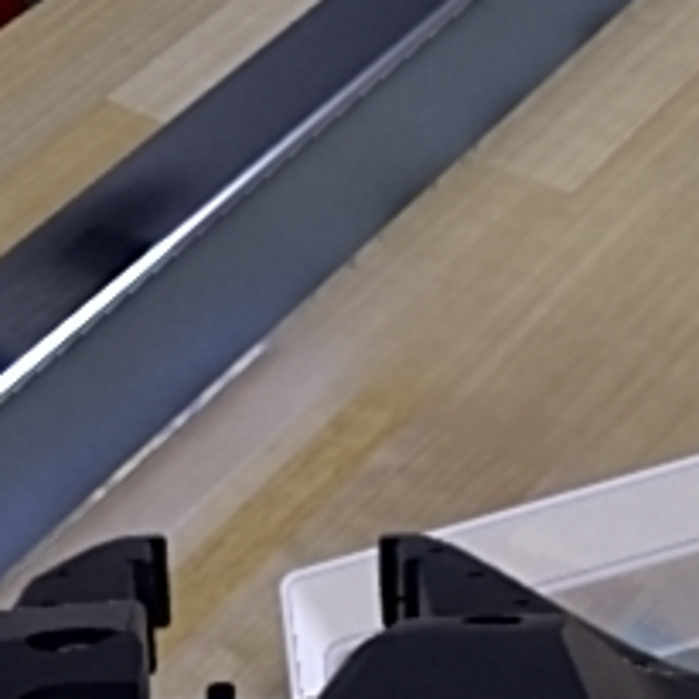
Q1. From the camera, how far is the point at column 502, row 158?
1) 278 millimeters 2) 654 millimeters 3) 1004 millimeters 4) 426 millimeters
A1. 4) 426 millimeters

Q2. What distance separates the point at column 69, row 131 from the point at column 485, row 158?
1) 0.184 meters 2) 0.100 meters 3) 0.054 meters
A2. 1) 0.184 meters

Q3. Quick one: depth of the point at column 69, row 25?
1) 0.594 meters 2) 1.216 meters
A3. 1) 0.594 meters

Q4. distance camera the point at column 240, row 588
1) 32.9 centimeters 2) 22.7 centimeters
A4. 1) 32.9 centimeters

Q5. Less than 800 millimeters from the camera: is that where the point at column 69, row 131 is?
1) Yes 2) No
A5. 1) Yes

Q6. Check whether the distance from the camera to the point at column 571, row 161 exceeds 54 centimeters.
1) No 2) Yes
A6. 1) No

